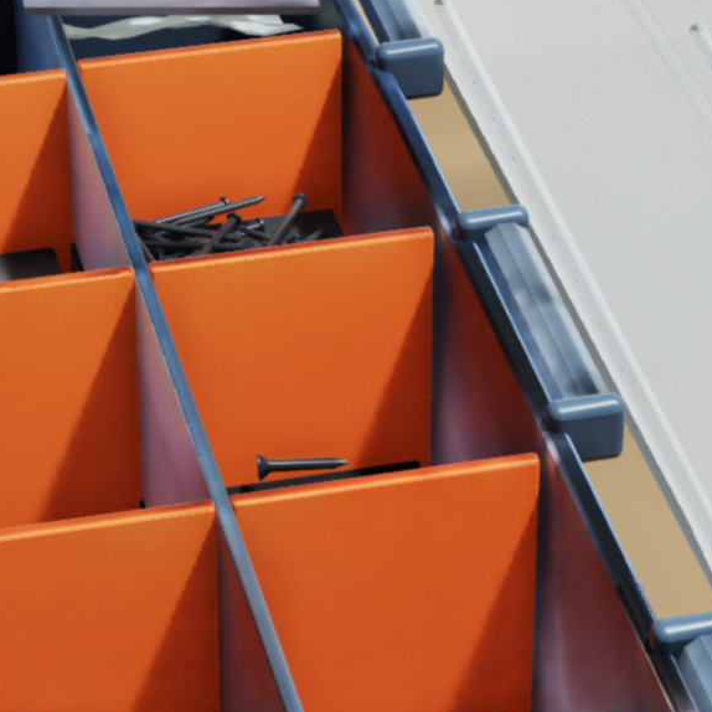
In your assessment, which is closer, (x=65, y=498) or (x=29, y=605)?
(x=29, y=605)

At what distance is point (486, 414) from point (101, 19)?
14.3 cm

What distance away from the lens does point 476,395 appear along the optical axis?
567 mm

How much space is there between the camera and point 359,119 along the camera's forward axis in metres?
0.622

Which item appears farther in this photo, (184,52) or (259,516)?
(184,52)

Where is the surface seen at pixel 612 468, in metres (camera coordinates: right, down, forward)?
(0.041, 0.018, 0.624)

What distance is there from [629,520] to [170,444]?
0.094 meters

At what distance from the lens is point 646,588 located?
0.600m

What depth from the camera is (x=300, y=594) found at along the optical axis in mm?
531

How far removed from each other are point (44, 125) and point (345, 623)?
4.66 inches

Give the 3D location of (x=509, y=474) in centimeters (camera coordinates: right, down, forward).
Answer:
(2.1, 1.6, 52.8)

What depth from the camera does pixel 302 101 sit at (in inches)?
24.66

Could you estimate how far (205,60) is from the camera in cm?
61.8

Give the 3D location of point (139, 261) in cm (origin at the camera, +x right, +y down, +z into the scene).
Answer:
(-3.2, -1.4, 56.8)

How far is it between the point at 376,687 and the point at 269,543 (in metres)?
0.032

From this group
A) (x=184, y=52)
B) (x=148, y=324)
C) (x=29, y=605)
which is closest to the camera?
(x=29, y=605)

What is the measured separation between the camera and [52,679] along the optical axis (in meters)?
0.529

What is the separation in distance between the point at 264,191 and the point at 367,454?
0.061m

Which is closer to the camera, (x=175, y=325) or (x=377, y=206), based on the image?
(x=175, y=325)

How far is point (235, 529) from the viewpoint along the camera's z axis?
51.5cm

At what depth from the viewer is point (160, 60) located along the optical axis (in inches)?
24.24

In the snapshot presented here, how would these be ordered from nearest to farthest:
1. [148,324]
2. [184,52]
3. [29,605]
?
[29,605] → [148,324] → [184,52]

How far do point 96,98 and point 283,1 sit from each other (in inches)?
1.39
